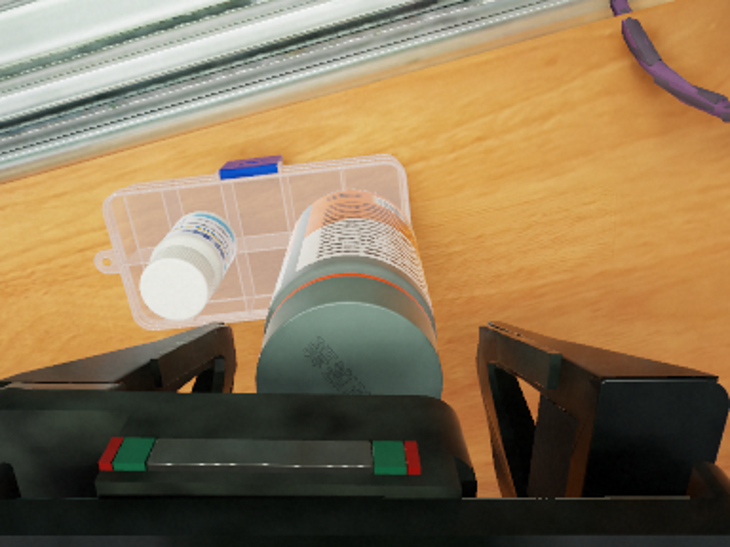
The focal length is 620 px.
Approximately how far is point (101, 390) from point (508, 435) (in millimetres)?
97

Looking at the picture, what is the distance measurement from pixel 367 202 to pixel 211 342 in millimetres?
103

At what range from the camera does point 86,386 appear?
97 mm

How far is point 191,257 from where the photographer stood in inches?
8.47

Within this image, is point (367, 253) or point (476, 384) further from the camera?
point (476, 384)

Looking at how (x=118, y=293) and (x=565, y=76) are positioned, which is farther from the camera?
(x=118, y=293)

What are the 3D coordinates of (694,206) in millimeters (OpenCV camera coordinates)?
(147, -30, 279)

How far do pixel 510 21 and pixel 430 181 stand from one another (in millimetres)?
73

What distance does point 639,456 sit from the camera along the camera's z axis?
10.2cm

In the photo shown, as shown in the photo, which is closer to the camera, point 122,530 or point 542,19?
point 122,530

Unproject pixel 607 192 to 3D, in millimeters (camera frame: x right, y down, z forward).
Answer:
(108, -36, 277)

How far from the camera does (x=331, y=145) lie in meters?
0.268

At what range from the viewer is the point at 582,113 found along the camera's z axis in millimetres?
263

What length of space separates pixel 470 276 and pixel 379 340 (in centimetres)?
14.0

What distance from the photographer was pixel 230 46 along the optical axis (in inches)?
9.85

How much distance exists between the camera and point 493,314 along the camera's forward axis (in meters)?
0.300

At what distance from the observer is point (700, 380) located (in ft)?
0.318
